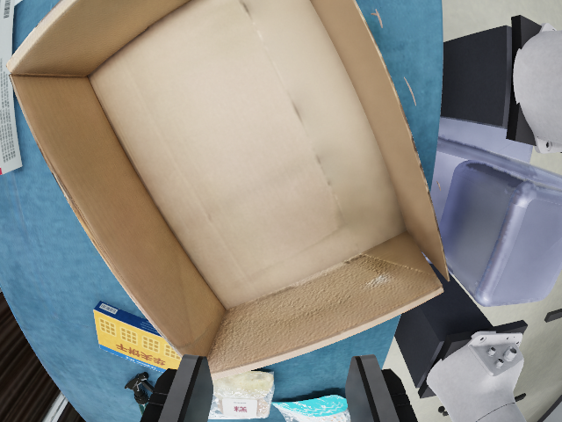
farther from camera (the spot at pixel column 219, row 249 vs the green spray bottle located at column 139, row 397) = the green spray bottle located at column 139, row 397
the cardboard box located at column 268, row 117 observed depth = 29.0 cm
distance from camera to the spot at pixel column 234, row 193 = 31.9 cm
